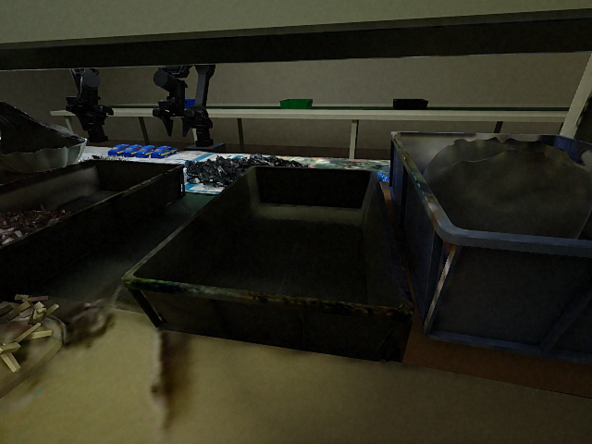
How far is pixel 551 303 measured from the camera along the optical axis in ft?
0.677

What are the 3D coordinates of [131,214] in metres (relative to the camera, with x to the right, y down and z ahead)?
(-0.341, -0.016, 0.560)

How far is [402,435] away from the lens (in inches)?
9.00

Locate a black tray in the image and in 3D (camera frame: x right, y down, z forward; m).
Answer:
[275,233], at (-0.041, 0.023, 0.534)

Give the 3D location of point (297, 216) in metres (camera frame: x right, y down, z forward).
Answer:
(0.003, -0.011, 0.598)

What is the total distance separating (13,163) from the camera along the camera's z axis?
2.258 ft

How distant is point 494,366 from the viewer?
26.5 cm

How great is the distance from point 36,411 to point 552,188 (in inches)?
24.64

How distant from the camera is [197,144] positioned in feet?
4.189

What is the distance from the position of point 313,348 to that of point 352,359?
0.044 metres

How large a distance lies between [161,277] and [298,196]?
0.387 metres

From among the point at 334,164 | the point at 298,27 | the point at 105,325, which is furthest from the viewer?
the point at 334,164

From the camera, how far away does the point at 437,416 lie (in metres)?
0.241

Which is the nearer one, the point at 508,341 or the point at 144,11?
the point at 144,11

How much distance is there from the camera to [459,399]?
0.254 metres

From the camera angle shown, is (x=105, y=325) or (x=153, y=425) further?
(x=105, y=325)

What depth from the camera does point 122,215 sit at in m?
0.537

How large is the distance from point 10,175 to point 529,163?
3.719 ft
